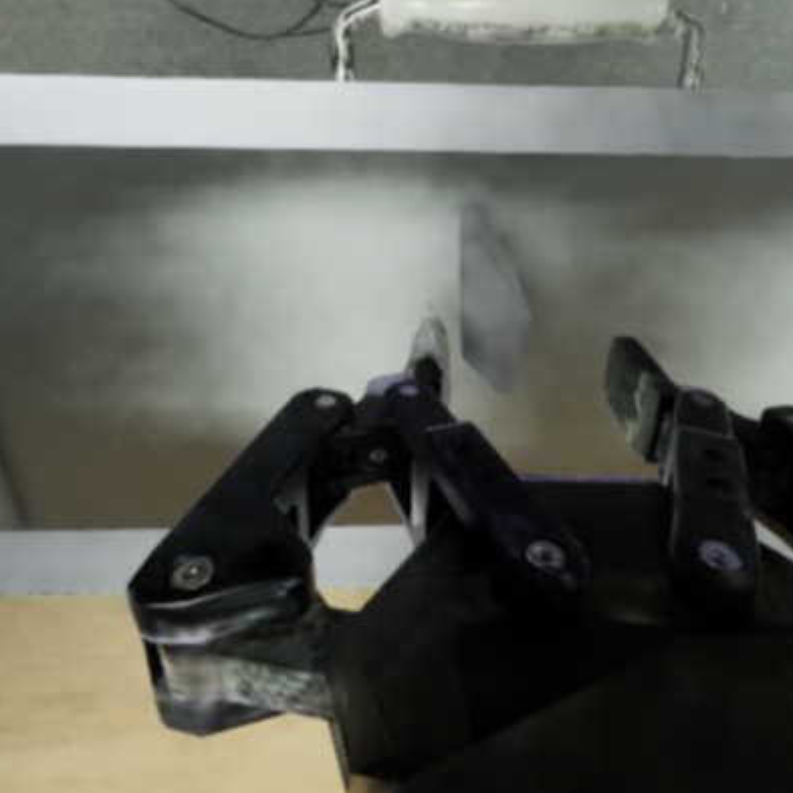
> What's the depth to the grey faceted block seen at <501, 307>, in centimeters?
19.1 centimeters from the camera.
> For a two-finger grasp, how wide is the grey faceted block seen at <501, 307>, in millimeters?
Somewhere near 23 millimeters.
